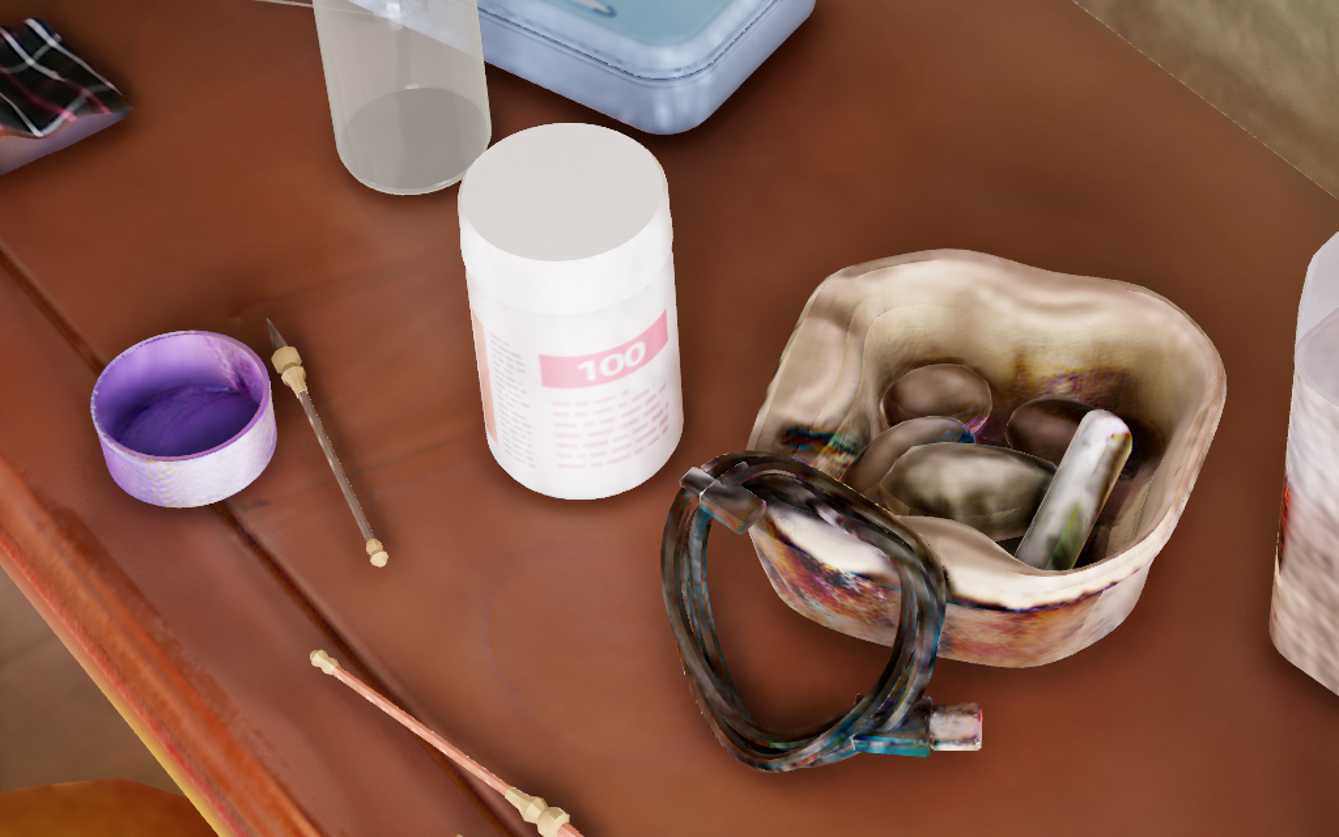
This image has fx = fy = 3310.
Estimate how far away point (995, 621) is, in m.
0.804
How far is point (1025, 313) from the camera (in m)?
0.859
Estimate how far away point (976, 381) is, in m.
0.868
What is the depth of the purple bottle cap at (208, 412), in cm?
87.9
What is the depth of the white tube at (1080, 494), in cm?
81.3
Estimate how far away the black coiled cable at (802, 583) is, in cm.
80.1
